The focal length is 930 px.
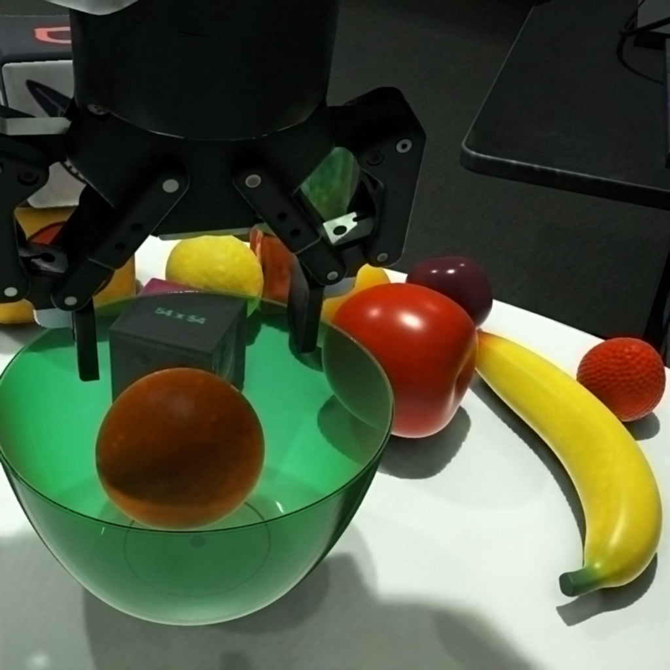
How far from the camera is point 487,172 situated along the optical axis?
681mm

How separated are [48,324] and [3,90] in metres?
0.189

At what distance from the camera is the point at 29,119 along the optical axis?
0.277 metres

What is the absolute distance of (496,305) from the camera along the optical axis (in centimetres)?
60.3

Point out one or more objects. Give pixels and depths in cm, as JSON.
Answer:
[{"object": "yellow banana", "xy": [521, 376], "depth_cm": 48.7}, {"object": "toy orange", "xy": [197, 431], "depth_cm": 37.0}]

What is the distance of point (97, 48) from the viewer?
24.3 cm

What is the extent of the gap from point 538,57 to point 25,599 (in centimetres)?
72.4

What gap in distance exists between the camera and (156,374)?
392 millimetres

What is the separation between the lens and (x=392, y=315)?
17.49 inches

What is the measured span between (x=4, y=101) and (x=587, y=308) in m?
1.784

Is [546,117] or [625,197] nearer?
[625,197]

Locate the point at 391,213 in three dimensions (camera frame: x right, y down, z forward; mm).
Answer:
(19, -42, 320)

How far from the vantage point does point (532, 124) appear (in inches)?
29.18

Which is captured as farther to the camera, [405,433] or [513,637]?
[405,433]

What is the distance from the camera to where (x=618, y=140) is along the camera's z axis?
728mm

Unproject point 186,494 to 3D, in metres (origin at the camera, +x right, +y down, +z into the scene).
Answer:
(-0.058, 0.063, 0.368)

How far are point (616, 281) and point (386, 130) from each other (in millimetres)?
2018

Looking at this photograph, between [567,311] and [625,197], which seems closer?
[625,197]
